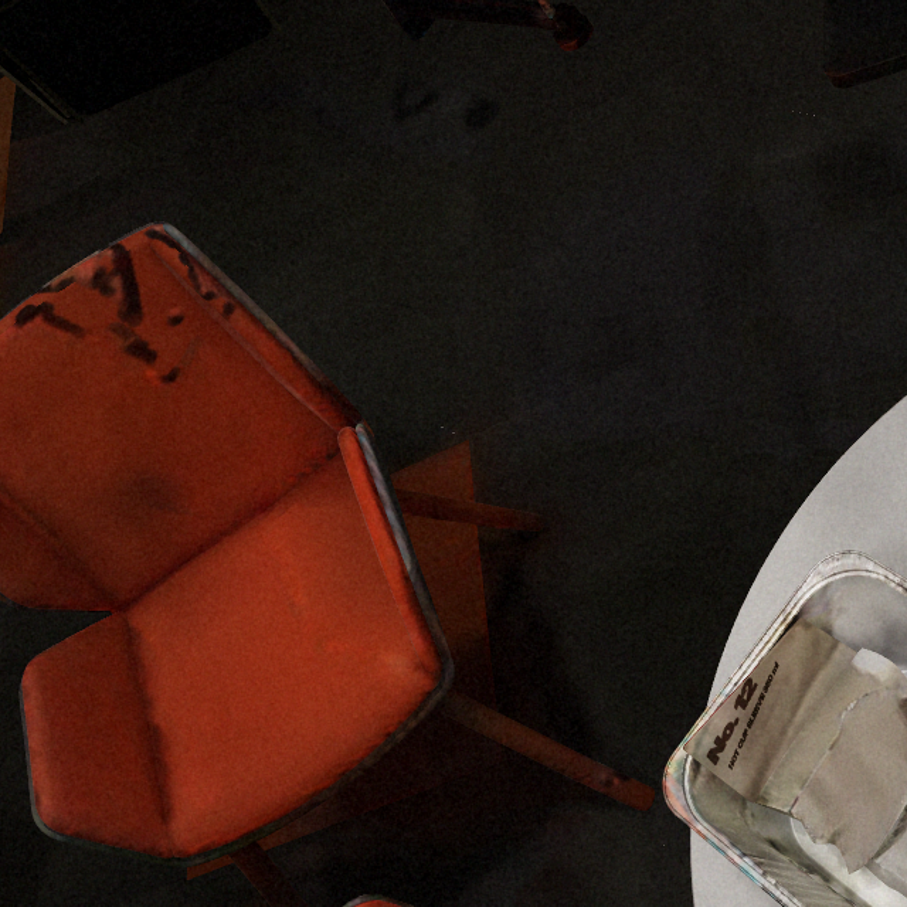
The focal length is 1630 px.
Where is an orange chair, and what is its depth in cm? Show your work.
Location: (230, 652)
Opposite edges: (126, 235), (338, 790)
Size in the image = √((338 - 126)² + (790 - 235)²) = 594 px
Physical size ≈ 76.0 cm
Depth = focal length · physical size / size in the image = 1630 · 76.0 / 594 = 208.6 cm
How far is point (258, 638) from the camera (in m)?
2.150
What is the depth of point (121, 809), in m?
2.064
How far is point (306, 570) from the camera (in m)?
2.173
